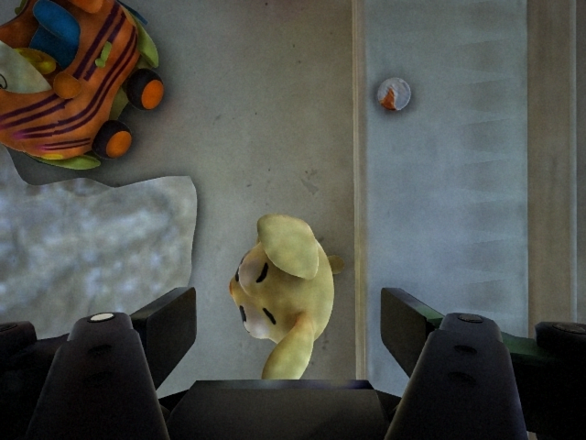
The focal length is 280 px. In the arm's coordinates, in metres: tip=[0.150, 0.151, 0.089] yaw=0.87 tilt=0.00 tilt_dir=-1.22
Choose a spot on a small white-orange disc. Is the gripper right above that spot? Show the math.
Small white-orange disc: at (397, 91)
Where the gripper would land: (290, 268)
Gap right in the picture: about 0.053 m
Gap up in the picture: about 0.100 m
Picture right, in the arm's axes = (cos(yaw), sin(yaw)) = (cos(0.87), sin(0.87)) = (0.645, 0.764)
Picture up, in the arm's axes = (-sin(yaw), cos(yaw)) = (-0.764, 0.645)
Move = gap right * picture right + gap up * picture up = 0.053 * (0.645, 0.764) + 0.100 * (-0.764, 0.645) = (-0.042, 0.105) m
Goal = tip + move = (0.150, 0.151) + (-0.042, 0.105) = (0.108, 0.256) m
Distance to move = sqrt((-0.042)^2 + 0.105^2) = 0.113 m
Lined up (within 0.02 m)? 0.113 >= 0.02, so no
